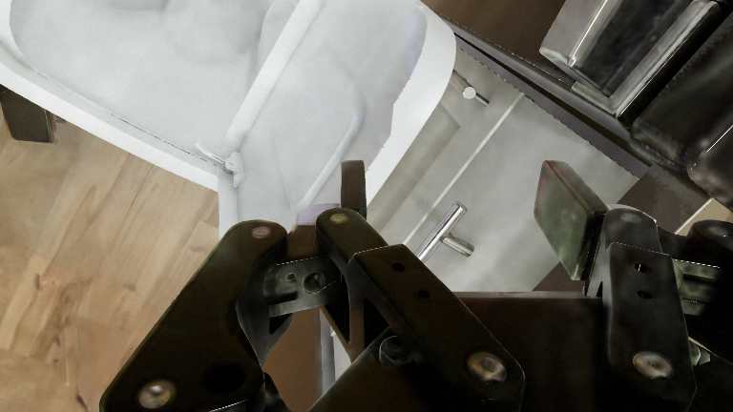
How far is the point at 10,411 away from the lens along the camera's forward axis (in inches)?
56.99

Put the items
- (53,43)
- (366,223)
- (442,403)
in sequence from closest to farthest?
(442,403) → (366,223) → (53,43)

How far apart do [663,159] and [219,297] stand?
7.78 inches

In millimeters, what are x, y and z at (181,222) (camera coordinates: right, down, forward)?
(-450, 41, 1211)

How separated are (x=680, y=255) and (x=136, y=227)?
4.127 feet

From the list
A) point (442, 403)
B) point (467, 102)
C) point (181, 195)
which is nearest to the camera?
point (442, 403)

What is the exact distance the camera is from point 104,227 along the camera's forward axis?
119.7cm

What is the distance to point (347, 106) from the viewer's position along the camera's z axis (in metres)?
0.377

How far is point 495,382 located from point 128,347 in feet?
4.979

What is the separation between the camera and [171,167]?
53.6 cm

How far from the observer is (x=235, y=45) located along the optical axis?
2.649 ft

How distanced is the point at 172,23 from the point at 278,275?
2.437 feet

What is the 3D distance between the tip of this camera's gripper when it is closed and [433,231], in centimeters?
18.0

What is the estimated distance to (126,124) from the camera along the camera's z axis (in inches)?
20.65

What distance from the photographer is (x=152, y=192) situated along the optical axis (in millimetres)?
1166

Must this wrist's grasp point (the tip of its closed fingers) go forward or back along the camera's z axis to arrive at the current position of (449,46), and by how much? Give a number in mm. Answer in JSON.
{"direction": "forward", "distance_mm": 109}

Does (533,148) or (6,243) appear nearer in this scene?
(533,148)

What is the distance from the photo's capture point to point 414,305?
8.6 cm

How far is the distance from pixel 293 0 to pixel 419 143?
0.316 metres

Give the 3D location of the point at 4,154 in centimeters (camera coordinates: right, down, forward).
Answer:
(-79.3, -11.4, 108.9)

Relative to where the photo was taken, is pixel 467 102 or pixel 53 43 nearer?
pixel 467 102

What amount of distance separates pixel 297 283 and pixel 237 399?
0.046m

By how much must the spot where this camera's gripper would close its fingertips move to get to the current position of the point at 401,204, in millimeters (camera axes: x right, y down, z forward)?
(7, 7, 329)

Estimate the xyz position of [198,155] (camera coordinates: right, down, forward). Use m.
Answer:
(-0.187, -0.056, 0.555)

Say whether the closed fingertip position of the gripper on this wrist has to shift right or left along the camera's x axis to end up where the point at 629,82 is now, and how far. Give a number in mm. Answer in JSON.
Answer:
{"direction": "right", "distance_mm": 102}

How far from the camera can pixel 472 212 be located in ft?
1.256
